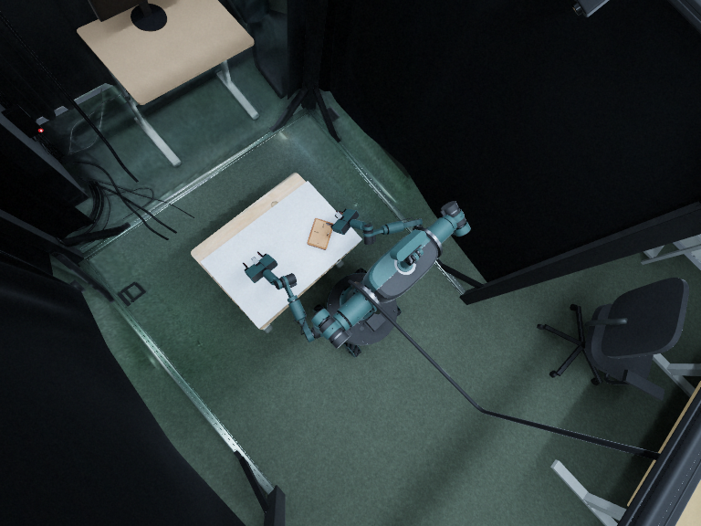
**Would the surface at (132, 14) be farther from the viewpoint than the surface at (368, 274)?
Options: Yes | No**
Yes

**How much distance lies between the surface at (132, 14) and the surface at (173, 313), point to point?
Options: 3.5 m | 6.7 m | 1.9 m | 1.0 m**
1.9 m

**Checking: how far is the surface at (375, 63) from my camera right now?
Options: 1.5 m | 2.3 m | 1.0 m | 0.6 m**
2.3 m

